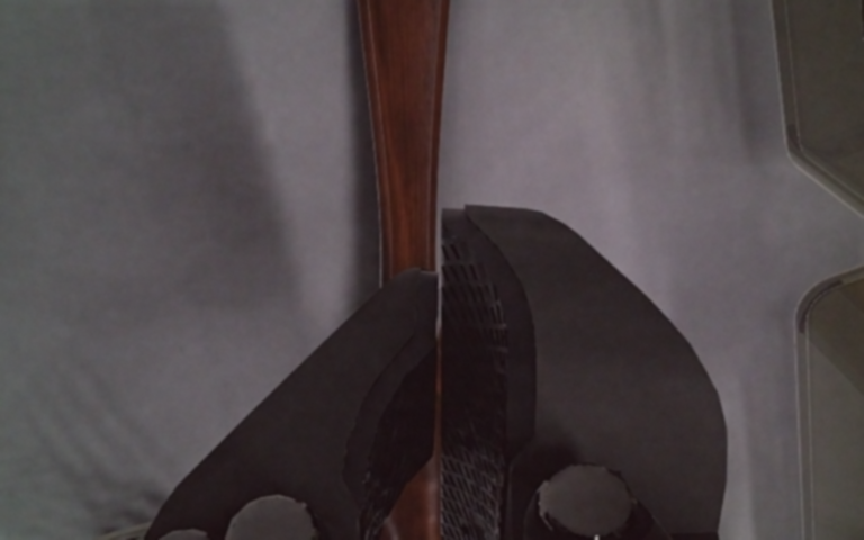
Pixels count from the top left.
Operator: How far ahead of the fingertips, along the approach axis, is point 84,430?
Robot: 1.8 centimetres.
Operator: How far does the hand need to go straight ahead to be even with point 500,197?
Robot: 4.9 centimetres.
Operator: Distance from the jaw tips to point 44,442 along the approach axis?
Robot: 1.6 centimetres.
